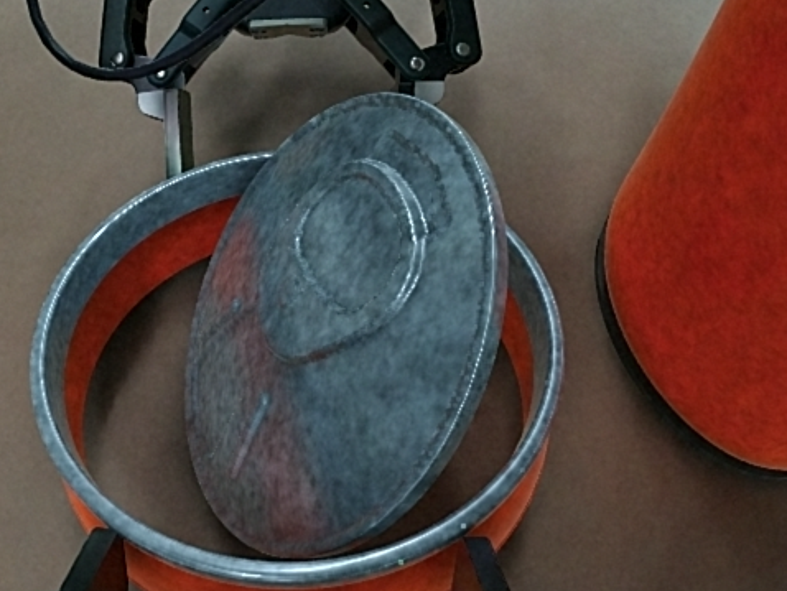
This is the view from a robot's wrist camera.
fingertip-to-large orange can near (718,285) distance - 16.4 cm
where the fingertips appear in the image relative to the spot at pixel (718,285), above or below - below
